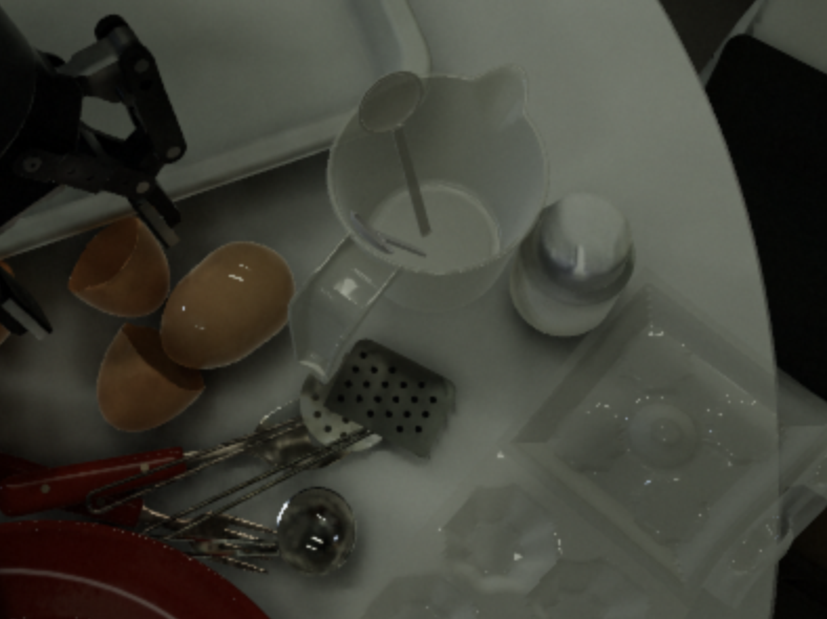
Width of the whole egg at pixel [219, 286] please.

4.2 cm

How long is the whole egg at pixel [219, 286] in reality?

6.3 cm

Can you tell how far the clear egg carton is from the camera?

45.9 cm

